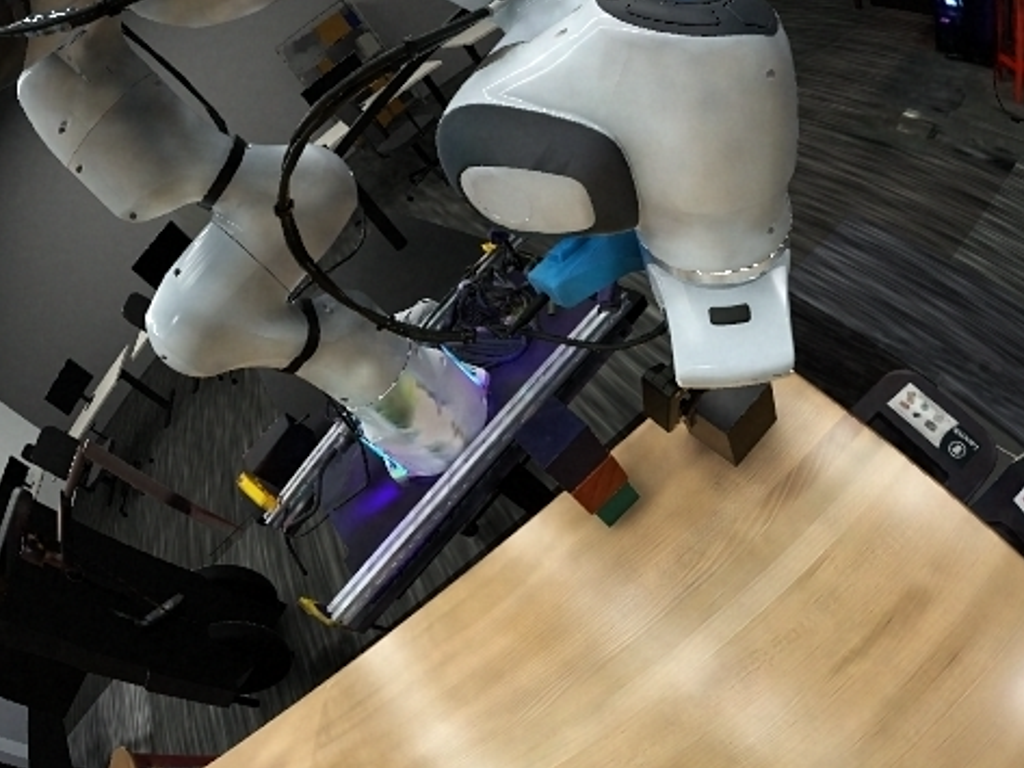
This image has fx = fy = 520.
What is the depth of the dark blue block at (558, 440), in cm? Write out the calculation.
Actual span ≈ 6.9 cm
Opposite edges: (532, 414), (590, 472)
Span in pixels = √((590 - 532)² + (472 - 414)²) = 82 px
Depth = focal length × actual span / span in pixels = 520 × 6.9 / 82 = 43.8 cm
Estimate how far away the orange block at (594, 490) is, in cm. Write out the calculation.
Actual span ≈ 5.1 cm
Opposite edges: (580, 505), (621, 465)
Span in pixels = √((621 - 580)² + (505 - 465)²) = 57 px
Depth = focal length × actual span / span in pixels = 520 × 5.1 / 57 = 46.5 cm
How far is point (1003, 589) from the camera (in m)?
0.289
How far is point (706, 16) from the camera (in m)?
0.136
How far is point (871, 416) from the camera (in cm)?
86.8
